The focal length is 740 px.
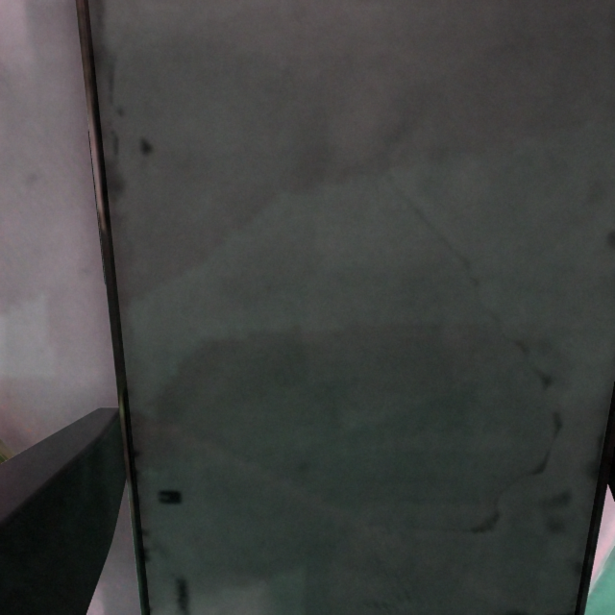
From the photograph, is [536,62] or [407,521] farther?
[407,521]

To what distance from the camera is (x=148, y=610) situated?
130 mm

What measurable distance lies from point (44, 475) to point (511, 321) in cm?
6.8

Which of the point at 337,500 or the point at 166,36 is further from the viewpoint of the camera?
the point at 337,500

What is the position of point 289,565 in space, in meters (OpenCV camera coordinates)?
(-0.003, 0.044, 0.126)

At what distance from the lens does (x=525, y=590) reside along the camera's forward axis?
12.8 centimetres

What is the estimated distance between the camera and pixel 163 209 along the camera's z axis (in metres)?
0.104

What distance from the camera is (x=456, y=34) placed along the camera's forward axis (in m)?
0.095

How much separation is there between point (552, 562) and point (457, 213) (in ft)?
0.209

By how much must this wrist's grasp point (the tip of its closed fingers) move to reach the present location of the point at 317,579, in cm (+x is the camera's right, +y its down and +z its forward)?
(-0.6, 2.6, 0.6)

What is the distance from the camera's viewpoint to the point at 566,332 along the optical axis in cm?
11.0

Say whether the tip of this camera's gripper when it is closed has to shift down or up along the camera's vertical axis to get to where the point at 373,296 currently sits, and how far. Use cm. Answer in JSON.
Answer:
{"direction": "up", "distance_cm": 2.3}

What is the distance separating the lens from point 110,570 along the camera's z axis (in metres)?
0.149

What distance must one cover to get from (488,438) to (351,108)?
0.182 ft

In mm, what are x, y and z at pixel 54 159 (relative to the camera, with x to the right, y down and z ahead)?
(-41, -24, 118)

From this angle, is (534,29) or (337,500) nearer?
(534,29)

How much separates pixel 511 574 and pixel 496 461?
0.023 m

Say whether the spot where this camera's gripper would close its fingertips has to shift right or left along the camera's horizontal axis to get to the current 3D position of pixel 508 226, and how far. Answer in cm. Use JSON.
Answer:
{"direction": "right", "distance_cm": 2.0}

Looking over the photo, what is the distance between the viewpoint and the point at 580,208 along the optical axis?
103 mm

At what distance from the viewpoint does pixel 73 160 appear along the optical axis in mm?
119

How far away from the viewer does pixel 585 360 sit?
0.111 metres

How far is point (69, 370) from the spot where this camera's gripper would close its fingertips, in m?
0.053

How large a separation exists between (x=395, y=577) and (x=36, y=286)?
79mm

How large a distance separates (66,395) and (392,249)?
0.067m

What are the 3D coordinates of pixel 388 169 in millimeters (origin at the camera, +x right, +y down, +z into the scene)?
(11, -19, 101)
